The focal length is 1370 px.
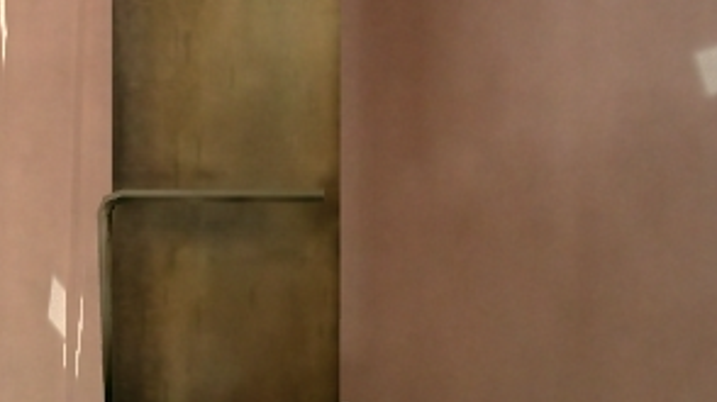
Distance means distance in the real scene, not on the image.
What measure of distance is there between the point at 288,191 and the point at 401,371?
0.066 meters

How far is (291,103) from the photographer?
74mm

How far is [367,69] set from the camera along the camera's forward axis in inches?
5.39

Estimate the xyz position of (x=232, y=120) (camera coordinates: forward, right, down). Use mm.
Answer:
(74, -7, -4)

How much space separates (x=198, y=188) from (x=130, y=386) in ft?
0.037

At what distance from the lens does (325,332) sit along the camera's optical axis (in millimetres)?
75

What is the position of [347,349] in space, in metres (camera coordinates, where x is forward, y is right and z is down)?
(0.139, -0.001, 0.015)

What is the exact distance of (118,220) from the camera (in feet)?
0.241

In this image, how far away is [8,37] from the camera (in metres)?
0.150

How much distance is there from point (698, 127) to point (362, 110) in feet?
0.104

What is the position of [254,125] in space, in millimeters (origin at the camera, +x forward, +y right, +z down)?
(74, -6, -4)

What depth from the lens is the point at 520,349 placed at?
133 mm

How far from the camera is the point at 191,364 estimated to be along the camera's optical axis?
0.074m

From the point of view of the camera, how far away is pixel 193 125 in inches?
2.90

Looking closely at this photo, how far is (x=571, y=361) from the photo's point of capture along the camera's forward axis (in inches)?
5.20
